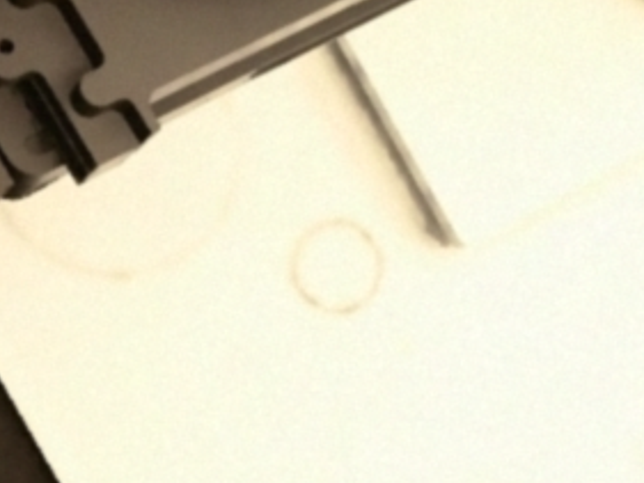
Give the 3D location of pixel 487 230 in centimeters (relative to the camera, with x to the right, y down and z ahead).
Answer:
(4.0, -0.3, 51.7)

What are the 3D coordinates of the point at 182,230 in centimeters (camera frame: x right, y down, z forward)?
(-3.4, -0.3, 52.5)

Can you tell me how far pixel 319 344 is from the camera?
0.525 metres

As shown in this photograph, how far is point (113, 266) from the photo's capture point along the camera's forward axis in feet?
1.717

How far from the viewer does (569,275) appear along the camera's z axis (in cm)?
53.2

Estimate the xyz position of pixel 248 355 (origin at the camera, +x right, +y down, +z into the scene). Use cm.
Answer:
(-1.8, 2.8, 52.4)

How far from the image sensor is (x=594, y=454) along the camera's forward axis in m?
0.528

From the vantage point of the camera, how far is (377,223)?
529 millimetres

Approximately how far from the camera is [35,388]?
0.520 meters

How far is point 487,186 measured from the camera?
518mm

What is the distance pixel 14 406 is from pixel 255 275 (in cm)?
6.6

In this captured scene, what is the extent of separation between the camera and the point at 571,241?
532 mm

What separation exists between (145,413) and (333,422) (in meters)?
0.046

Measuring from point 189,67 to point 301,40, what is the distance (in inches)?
1.65

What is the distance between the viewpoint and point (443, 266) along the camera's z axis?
0.529 meters
